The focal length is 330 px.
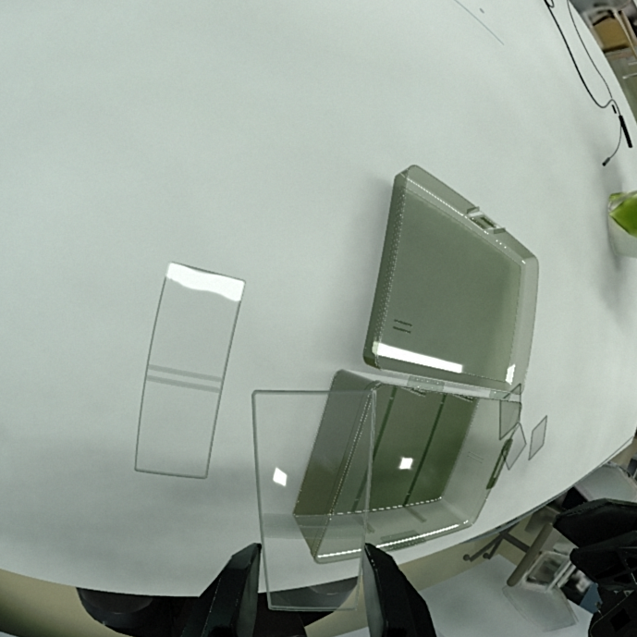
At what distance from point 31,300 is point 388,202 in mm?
209

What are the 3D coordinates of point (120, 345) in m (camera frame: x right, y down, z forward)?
(-0.096, 0.013, 0.141)

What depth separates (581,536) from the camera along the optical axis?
3.88 inches

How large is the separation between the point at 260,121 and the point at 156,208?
0.073 meters

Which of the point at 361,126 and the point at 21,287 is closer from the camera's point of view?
the point at 21,287

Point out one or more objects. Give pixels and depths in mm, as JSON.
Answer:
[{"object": "long clear divider", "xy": [321, 433], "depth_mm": 105}, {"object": "plastic box", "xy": [437, 273], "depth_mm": 196}]

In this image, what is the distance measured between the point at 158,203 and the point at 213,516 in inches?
7.07

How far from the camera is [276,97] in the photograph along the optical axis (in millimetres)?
158

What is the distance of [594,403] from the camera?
466 millimetres

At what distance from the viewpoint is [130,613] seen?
0.579 feet

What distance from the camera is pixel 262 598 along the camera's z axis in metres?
0.243

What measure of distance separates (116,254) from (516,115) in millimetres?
375

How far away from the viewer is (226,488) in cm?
17.3

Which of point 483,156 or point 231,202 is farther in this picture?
point 483,156

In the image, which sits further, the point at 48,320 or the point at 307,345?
the point at 307,345

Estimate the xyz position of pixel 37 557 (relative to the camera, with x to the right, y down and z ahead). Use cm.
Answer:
(-18.1, 15.4, 11.8)

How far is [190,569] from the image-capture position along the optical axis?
167 millimetres

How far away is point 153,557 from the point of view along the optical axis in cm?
15.5
